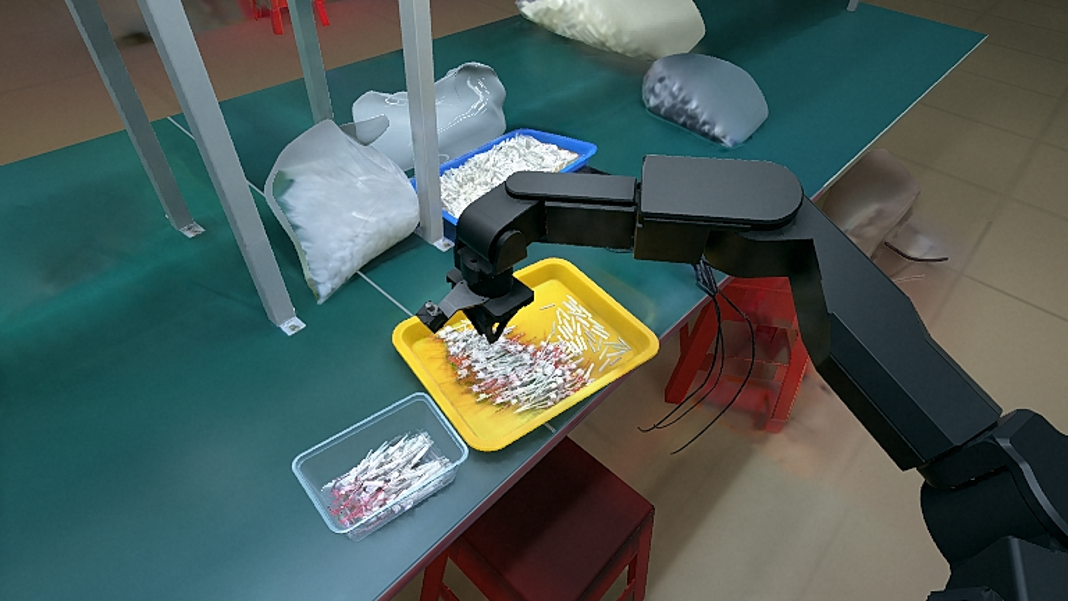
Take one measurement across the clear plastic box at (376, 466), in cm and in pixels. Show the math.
Real size ~ 17.2 cm
Edges: (315, 506), (448, 421)
Size in the image = sqrt((448 - 315)**2 + (506 - 421)**2) = 158 px
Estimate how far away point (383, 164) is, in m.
1.029
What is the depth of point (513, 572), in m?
0.907
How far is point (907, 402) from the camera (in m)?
0.512
